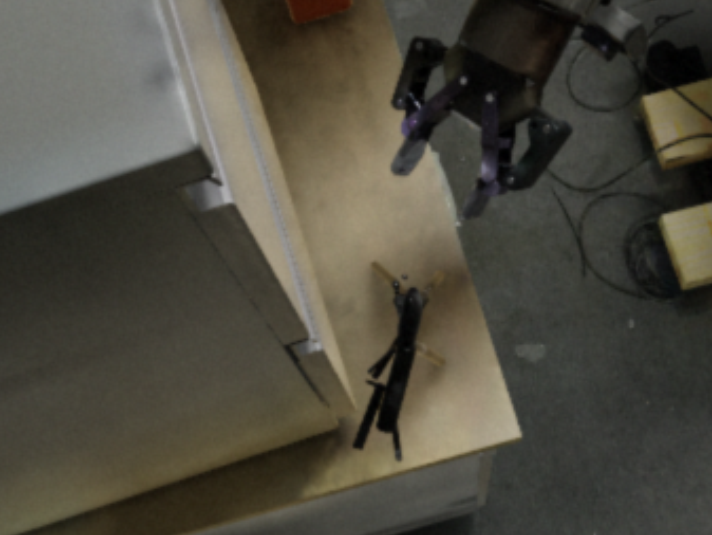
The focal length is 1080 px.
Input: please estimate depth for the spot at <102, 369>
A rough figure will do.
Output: 0.69 m.
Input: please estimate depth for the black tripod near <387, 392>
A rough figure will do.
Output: 0.91 m.
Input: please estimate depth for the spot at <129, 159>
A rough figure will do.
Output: 0.46 m.
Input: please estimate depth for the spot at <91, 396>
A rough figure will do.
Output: 0.74 m.
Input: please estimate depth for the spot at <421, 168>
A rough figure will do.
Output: 1.18 m.
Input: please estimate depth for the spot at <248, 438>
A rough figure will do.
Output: 1.02 m.
